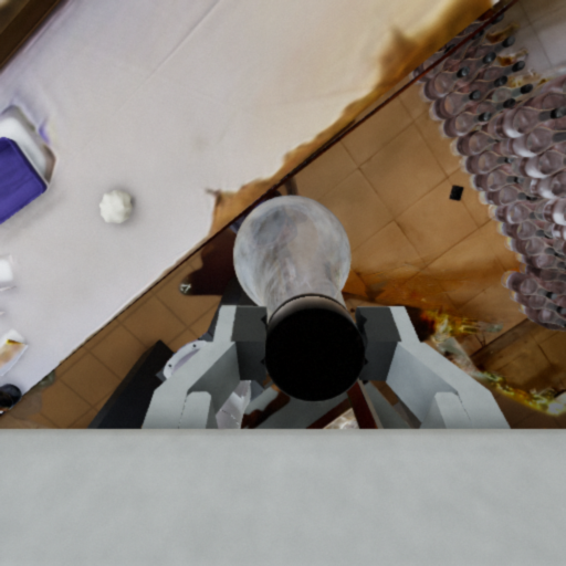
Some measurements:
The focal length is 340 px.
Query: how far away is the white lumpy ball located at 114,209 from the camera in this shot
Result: 38.0 cm.
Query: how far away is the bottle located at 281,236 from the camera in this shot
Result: 19.6 cm.
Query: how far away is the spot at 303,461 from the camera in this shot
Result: 6.0 cm.
